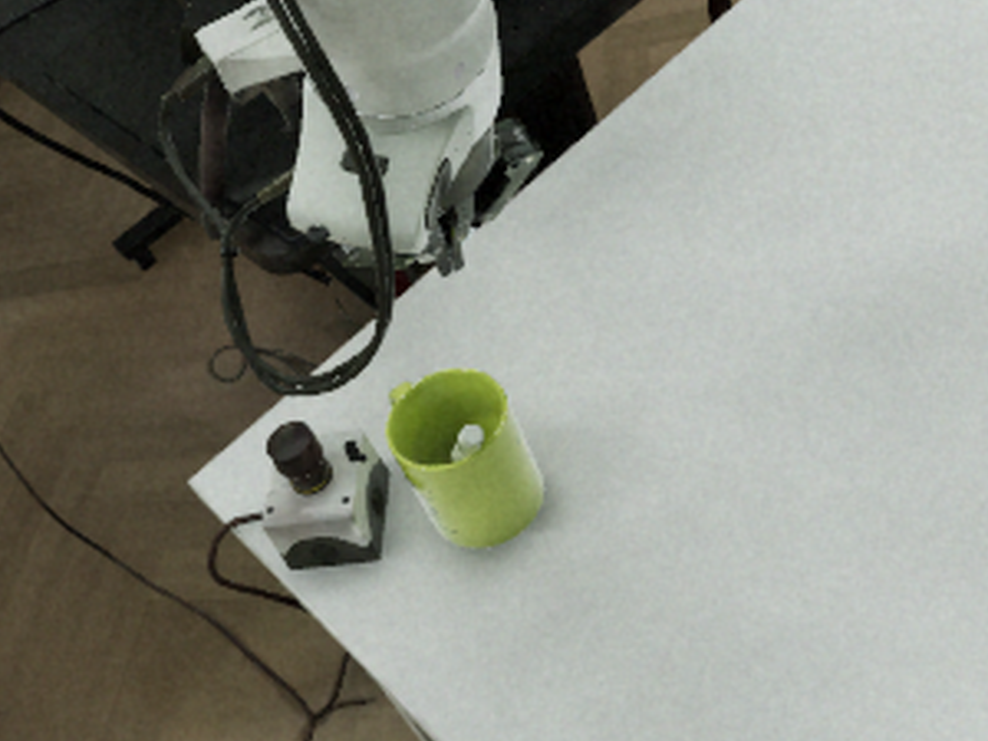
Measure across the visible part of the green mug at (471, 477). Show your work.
Real span ~ 12.5 cm
Edge pixels: (427, 376), (501, 543)
Span in the image = sqrt((501 - 427)**2 + (543 - 376)**2) = 183 px
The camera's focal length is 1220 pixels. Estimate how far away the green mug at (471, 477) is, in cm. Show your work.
Distance = focal length * real span / span in the image = 1220 * 12.5 / 183 = 83.3 cm
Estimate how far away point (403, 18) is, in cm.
46.6
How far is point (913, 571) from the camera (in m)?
0.719
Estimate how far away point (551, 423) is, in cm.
89.9
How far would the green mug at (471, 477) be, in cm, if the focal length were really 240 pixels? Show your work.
Distance = focal length * real span / span in the image = 240 * 12.5 / 183 = 16.4 cm
